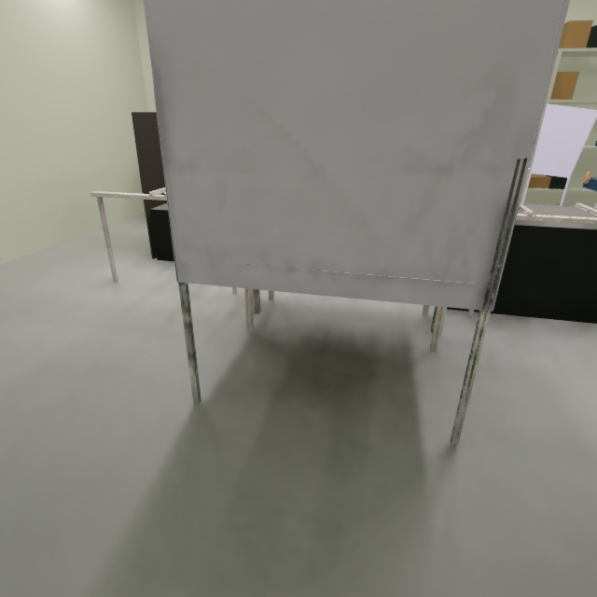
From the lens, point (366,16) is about 114.1 centimetres away.
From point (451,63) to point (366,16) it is 28.7 centimetres.
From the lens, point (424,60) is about 115.6 centimetres away.
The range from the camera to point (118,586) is 116.6 centimetres.
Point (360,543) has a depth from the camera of 129.5 centimetres.
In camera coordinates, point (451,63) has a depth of 114.6 centimetres.
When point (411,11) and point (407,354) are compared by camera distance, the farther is point (407,354).
